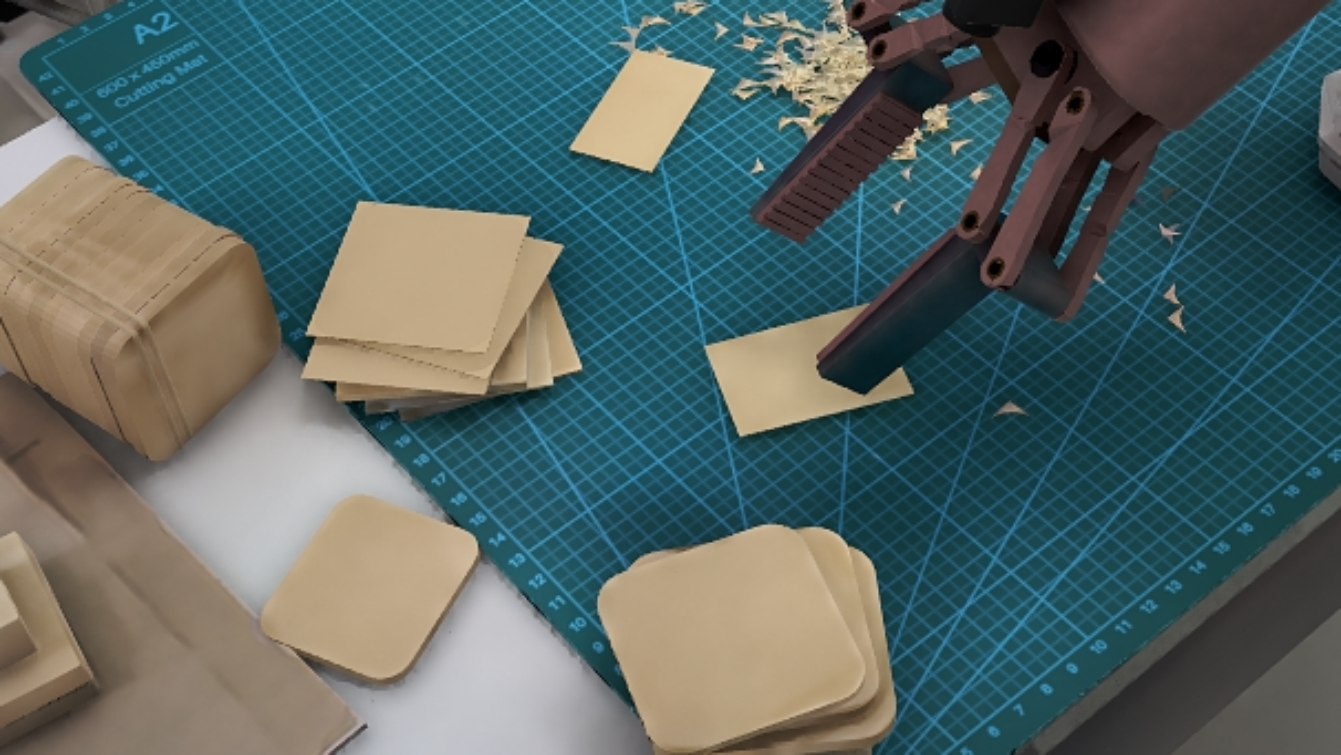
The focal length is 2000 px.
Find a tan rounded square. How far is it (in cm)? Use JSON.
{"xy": [715, 645], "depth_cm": 52.8}
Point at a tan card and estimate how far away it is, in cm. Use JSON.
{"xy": [423, 282], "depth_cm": 64.7}
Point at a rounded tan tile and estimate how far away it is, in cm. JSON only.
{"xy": [359, 612], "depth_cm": 58.7}
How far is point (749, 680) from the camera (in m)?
0.521
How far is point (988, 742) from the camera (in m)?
0.547
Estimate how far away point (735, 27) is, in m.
0.735
